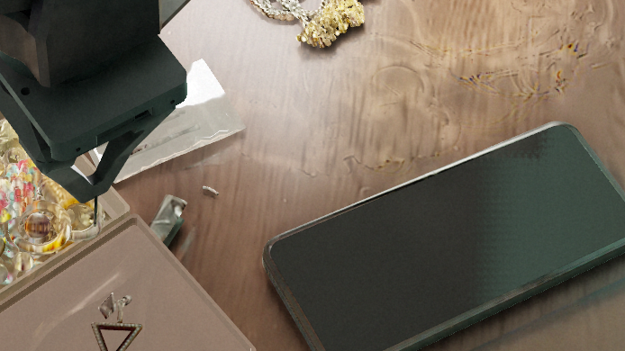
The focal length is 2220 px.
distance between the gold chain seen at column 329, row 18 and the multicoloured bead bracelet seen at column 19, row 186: 18.8 cm
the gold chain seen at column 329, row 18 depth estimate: 109.4 cm
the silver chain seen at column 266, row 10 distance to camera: 110.5 cm
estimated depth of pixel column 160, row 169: 104.7 cm
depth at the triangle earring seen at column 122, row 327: 97.5 cm
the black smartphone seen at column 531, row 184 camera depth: 104.1 cm
